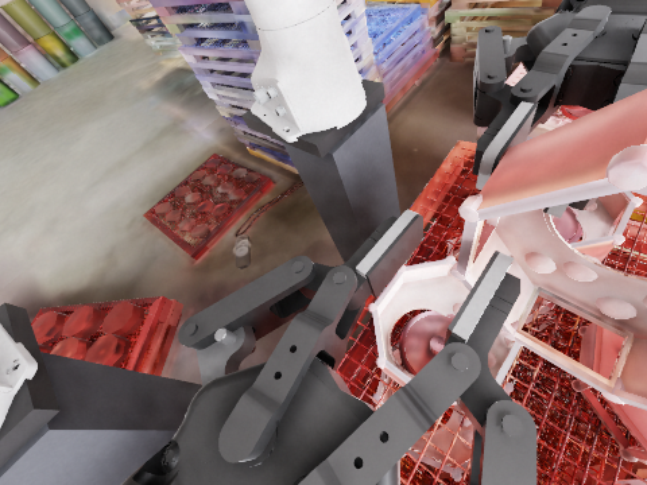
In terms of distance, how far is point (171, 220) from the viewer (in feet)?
5.750

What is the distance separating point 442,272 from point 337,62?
1.051 feet

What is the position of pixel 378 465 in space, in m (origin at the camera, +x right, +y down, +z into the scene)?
(0.014, 0.057, 0.072)

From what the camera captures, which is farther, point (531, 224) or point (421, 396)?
point (531, 224)

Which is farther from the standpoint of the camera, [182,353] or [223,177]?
[223,177]

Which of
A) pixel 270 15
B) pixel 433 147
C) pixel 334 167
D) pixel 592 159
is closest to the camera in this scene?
pixel 592 159

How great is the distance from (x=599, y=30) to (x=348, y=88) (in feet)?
1.117

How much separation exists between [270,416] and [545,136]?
0.419ft

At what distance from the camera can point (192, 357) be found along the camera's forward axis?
127.9cm

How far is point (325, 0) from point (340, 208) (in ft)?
1.095

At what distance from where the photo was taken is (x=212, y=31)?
108.1 cm

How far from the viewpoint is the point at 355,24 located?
4.012 ft

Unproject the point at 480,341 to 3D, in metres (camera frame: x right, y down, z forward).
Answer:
(0.052, 0.032, 0.088)

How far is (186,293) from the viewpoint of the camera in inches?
58.65

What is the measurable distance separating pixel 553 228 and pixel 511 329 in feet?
0.181

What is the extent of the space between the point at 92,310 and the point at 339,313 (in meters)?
1.440

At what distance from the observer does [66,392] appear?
40.0cm

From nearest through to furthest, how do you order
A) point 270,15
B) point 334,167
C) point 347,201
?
point 270,15, point 334,167, point 347,201

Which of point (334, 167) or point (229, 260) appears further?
point (229, 260)

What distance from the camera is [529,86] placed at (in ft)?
0.382

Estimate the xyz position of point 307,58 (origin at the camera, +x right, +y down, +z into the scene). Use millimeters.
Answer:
(-17, -241, 378)

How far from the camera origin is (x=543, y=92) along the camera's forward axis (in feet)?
0.385

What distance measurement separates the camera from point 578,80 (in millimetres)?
124
